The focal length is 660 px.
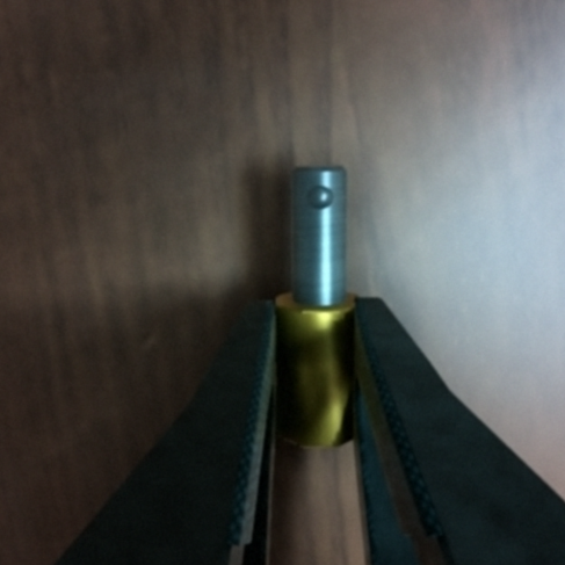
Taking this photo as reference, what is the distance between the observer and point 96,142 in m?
0.13

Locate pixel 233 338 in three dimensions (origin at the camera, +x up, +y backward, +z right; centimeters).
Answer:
(-0.9, -10.5, -0.8)

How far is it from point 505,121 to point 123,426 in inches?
4.05

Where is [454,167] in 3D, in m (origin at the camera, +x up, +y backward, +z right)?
(0.024, -0.135, 0.035)

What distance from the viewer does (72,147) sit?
0.13 m

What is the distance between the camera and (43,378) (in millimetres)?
143

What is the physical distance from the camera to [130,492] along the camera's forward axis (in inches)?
2.86

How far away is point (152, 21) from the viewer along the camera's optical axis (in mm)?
130

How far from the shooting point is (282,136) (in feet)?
0.44

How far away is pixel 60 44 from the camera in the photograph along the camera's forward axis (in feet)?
0.43

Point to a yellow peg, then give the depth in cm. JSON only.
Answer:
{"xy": [308, 368], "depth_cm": 11.6}

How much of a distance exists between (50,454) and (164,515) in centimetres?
8.7

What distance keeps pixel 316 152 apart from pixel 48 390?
0.08m

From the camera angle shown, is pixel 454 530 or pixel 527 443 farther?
pixel 527 443

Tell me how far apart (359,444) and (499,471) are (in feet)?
0.14

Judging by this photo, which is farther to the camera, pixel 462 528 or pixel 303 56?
pixel 303 56

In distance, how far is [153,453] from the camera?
3.10 inches
